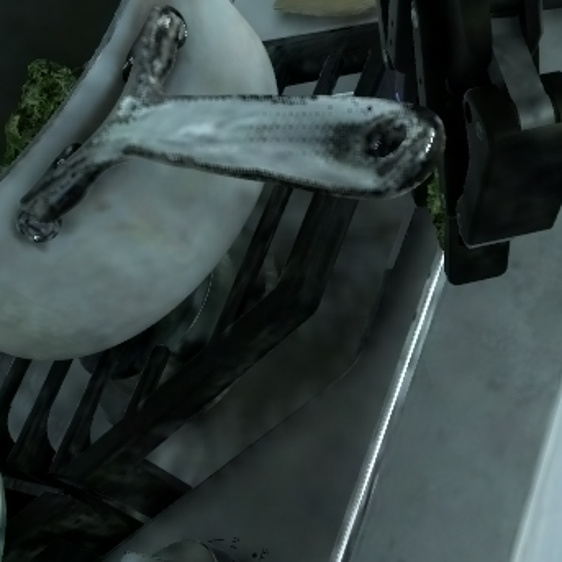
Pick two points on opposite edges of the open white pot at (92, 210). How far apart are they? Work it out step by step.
True size: about 17.9 cm
Edge pixels: (10, 355), (232, 4)
Size in pixels = sqrt((232 - 10)^2 + (355 - 4)^2) = 415 px
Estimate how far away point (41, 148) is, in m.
0.35
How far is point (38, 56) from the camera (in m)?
0.53
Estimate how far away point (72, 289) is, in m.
0.40
